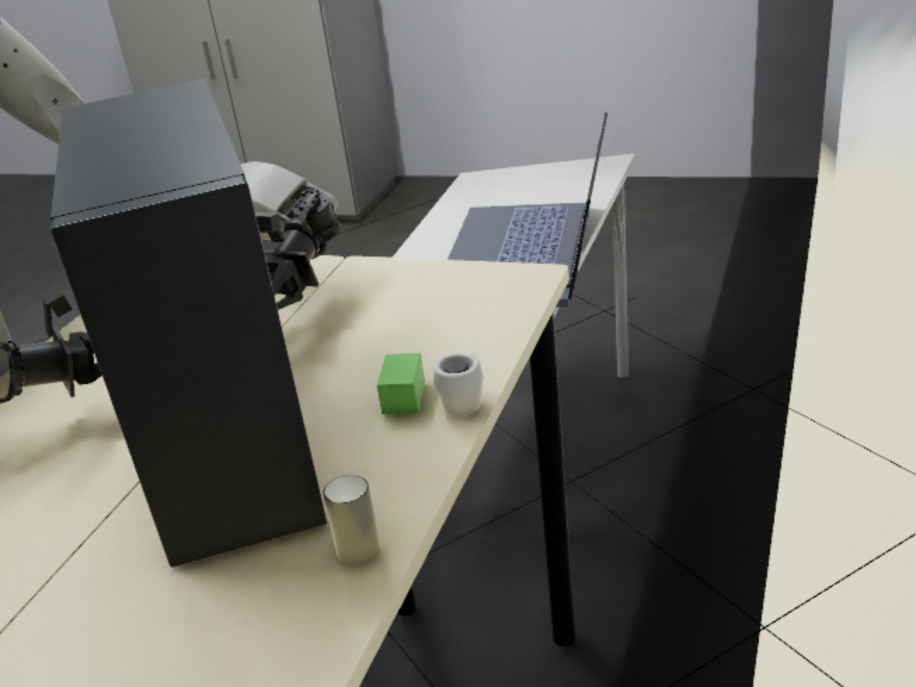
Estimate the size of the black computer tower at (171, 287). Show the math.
Physical size ≈ 57.2 cm
Edge pixels: (118, 97), (245, 546)
Size in the image = √((245 - 118)² + (546 - 97)²) = 467 px
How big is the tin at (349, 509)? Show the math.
Physical size ≈ 9.9 cm
Edge pixels: (343, 475), (360, 563)
Size in the image = √((360 - 343)² + (563 - 475)²) = 90 px
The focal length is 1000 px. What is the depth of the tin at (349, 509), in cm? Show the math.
Distance from the camera = focal length · physical size / size in the image = 1000 · 9.9 / 90 = 110.0 cm
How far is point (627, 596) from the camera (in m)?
2.064
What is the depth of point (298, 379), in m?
1.447
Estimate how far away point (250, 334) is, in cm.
101.1
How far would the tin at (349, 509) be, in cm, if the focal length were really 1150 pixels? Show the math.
Distance from the camera = focal length · physical size / size in the image = 1150 · 9.9 / 90 = 126.5 cm
